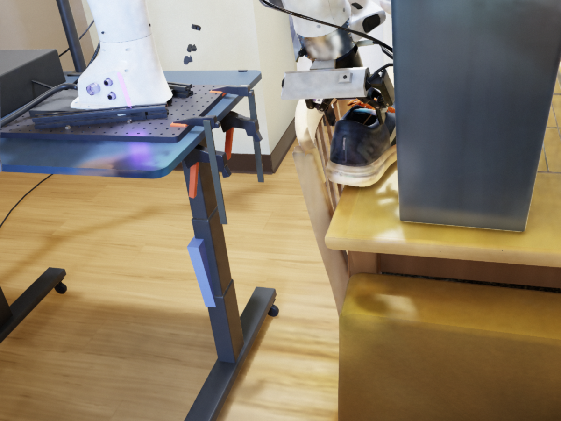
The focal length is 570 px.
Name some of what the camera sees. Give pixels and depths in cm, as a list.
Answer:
- grey bin [466,121]: 77.0 cm

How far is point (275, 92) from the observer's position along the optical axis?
8.999ft

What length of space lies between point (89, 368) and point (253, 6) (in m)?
1.534

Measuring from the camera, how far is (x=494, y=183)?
806 mm

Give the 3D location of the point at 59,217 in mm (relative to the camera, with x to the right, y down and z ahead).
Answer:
(-995, 34, 2590)

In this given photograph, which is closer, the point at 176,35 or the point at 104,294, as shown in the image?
the point at 104,294

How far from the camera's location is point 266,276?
2.068 meters

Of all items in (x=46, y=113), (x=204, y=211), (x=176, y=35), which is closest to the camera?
(x=46, y=113)

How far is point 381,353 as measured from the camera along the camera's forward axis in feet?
2.828

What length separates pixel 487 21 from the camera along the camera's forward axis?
2.280ft

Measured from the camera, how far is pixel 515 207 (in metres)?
0.816

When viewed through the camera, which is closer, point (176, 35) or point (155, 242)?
point (155, 242)

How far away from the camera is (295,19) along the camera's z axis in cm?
82.2

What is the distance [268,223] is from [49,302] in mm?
883

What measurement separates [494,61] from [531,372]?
42.8cm

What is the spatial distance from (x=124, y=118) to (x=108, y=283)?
107.3 centimetres

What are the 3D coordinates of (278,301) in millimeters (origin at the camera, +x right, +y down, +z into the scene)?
(-6, 308, 1939)

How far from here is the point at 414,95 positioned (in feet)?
2.539
